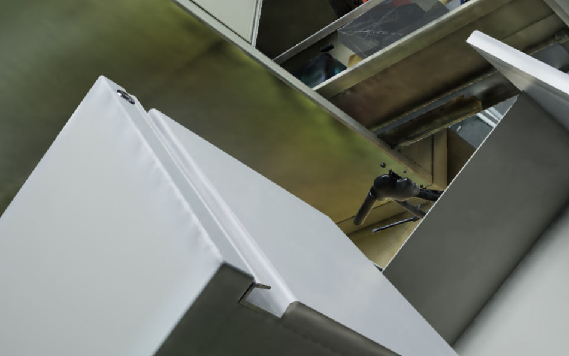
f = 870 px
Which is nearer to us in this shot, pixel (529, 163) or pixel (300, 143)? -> pixel (529, 163)
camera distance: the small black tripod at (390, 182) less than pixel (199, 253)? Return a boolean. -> false
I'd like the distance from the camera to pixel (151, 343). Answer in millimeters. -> 564 mm
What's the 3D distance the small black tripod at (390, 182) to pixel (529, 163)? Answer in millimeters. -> 186 mm
